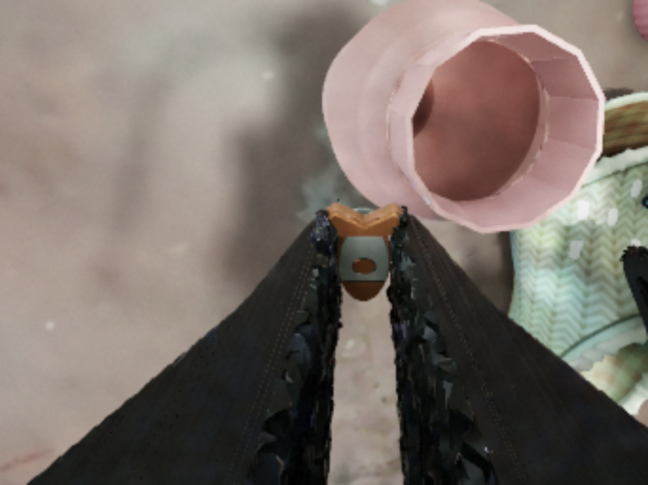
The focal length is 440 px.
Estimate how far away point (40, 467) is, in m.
0.340
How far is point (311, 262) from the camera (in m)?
0.061
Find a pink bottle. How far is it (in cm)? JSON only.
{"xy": [504, 125], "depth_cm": 18.3}
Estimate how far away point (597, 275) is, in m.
0.261
